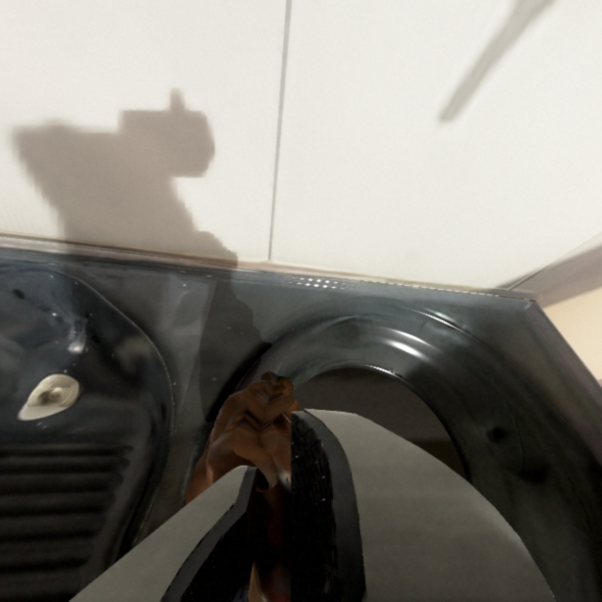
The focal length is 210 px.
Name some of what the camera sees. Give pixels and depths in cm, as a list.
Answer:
- white drain plug [42, 395]: 31.5 cm

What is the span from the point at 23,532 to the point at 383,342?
48.4 centimetres

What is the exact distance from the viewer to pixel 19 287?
0.981 ft

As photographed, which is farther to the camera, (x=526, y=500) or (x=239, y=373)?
(x=526, y=500)

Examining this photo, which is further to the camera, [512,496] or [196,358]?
[512,496]

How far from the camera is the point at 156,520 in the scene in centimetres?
17.3

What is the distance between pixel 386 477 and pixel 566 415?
464 millimetres

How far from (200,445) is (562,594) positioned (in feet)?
1.44

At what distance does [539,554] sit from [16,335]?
76.8cm

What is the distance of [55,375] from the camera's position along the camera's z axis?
1.073ft

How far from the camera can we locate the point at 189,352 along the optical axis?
0.824ft

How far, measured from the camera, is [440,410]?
400 millimetres

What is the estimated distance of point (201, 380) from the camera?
23.7 cm

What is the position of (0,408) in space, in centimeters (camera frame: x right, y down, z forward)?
(-41.6, 14.9, 29.6)

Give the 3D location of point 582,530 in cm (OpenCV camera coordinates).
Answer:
(34.7, 28.3, 26.3)

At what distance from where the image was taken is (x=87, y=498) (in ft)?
0.76

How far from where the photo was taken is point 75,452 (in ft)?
0.85
